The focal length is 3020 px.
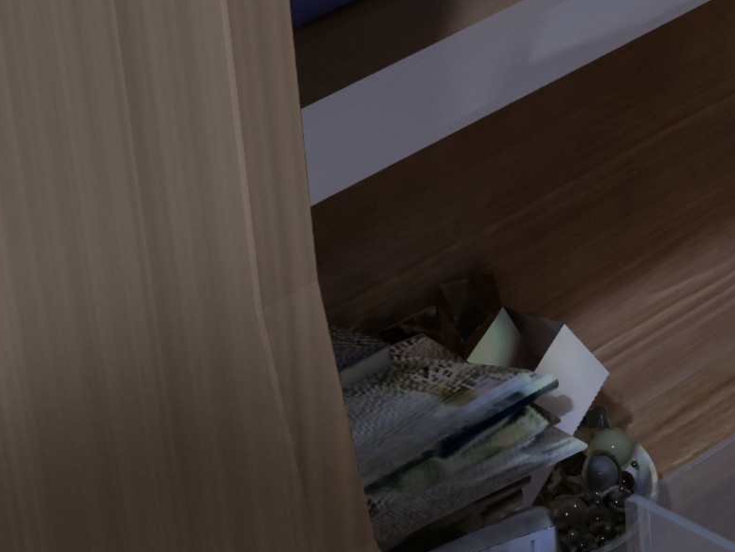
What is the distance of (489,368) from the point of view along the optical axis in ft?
3.824

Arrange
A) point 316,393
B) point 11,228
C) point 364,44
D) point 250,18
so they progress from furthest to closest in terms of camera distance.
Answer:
point 364,44
point 11,228
point 316,393
point 250,18

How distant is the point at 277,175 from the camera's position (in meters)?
0.642

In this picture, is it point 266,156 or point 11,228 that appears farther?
point 11,228

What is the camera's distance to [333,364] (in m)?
0.670

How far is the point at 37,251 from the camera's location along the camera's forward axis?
2.355ft

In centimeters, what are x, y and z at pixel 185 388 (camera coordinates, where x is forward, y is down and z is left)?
(69.1, 2.6, 4.2)

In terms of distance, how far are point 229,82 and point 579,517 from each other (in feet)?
2.043

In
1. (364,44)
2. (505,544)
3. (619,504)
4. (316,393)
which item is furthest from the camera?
(619,504)

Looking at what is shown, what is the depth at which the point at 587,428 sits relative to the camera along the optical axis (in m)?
1.285

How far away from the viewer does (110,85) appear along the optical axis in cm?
66.1

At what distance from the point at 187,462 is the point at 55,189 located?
7.0 cm

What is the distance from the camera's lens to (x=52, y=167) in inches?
27.39

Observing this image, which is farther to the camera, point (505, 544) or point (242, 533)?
point (505, 544)

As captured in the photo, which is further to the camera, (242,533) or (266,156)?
(242,533)

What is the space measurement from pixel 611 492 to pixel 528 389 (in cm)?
11.3

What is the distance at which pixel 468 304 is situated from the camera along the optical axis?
1255 mm

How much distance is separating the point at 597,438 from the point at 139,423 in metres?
0.568

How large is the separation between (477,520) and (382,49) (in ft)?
0.981

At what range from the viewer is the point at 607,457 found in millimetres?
1248

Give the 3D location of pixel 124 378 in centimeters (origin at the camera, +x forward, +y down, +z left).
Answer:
(71.1, 2.4, 5.7)

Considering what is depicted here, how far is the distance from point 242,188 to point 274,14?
38 mm

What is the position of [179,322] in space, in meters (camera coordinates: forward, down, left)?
(0.680, 0.010, 0.042)
